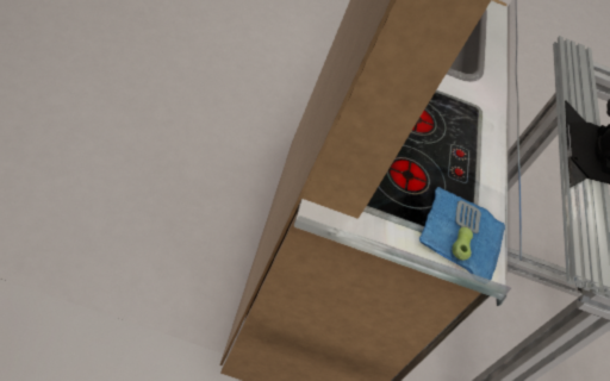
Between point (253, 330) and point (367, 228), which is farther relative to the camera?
point (253, 330)

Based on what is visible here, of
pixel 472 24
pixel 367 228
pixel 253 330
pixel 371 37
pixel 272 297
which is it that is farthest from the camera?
pixel 253 330

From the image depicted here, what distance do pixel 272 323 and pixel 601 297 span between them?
47.0cm

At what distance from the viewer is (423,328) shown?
0.927m

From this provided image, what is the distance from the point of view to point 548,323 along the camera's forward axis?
0.919 metres

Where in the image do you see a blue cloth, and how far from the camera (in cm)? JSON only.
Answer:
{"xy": [485, 254], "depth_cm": 81.6}

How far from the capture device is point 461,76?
1027 millimetres

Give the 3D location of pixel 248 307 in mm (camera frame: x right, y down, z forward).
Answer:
(-88, 183, 1017)

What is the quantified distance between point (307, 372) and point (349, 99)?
0.601 m

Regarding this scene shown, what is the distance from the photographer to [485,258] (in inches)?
31.97

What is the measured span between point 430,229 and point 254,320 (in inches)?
13.74

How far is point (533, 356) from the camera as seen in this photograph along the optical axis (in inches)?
36.56

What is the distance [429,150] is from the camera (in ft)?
2.968

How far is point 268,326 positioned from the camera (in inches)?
40.12

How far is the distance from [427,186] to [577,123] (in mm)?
267

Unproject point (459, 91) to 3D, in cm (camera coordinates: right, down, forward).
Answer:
(24.0, -15.5, 101.2)

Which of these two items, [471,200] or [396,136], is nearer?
[396,136]

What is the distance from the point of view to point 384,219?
0.811 metres
